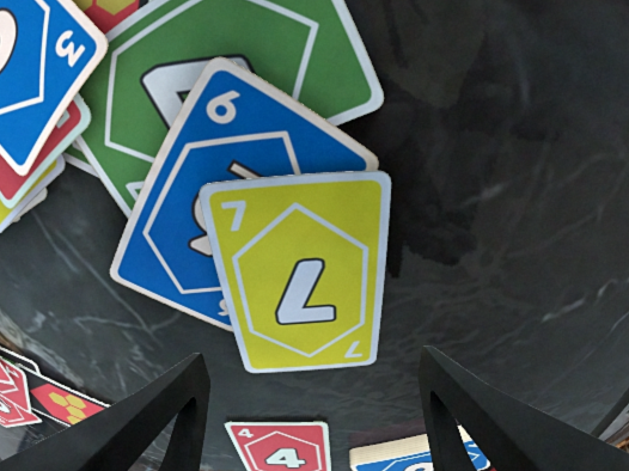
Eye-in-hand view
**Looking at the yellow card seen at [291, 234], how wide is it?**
2.2 inches

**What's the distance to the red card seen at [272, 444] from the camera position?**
7.6 inches

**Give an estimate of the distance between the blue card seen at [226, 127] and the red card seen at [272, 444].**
6.7 inches

